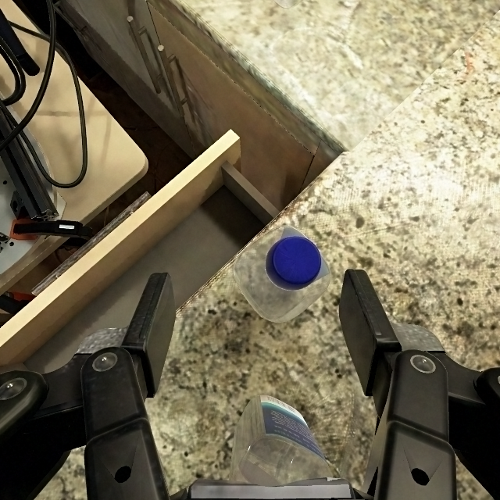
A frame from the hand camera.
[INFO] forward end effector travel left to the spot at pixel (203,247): 329 mm.
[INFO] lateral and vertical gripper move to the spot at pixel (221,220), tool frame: 48 mm left, then 139 mm down.
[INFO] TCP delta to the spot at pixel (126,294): 185 mm left, then 223 mm down, then 282 mm forward.
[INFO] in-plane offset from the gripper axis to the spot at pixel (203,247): 74 mm left, then 170 mm down.
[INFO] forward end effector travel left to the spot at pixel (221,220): 358 mm.
